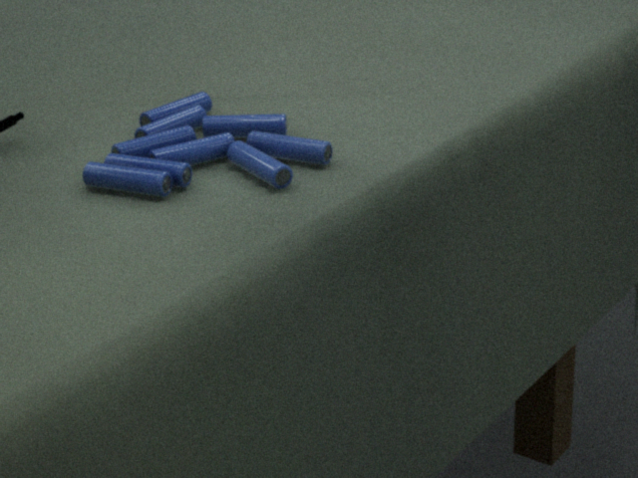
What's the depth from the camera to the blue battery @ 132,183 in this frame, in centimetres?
93.8 centimeters.
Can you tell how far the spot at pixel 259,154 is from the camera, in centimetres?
95.9 centimeters.
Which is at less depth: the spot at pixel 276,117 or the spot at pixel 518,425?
The spot at pixel 276,117.
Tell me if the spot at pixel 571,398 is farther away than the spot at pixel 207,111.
Yes.
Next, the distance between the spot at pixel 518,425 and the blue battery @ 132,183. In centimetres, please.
76.9 centimeters.
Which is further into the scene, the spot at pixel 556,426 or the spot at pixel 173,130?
The spot at pixel 556,426.
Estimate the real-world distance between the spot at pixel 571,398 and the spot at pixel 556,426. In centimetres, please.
4.2 centimeters.
